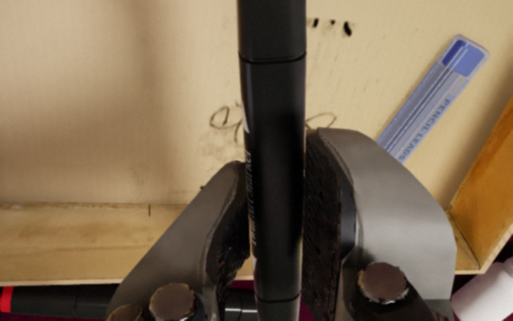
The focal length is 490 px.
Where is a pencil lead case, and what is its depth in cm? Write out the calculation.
Location: (426, 106)
Endpoints: (407, 99), (436, 122)
Size in pixels = √((436 − 407)² + (122 − 99)²) = 37 px
True size ≈ 1.6 cm
Depth = focal length × true size ÷ size in pixels = 490 × 1.6 ÷ 37 = 21.2 cm
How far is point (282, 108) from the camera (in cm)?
10.8
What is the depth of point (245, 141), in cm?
11.7
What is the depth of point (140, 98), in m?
0.185
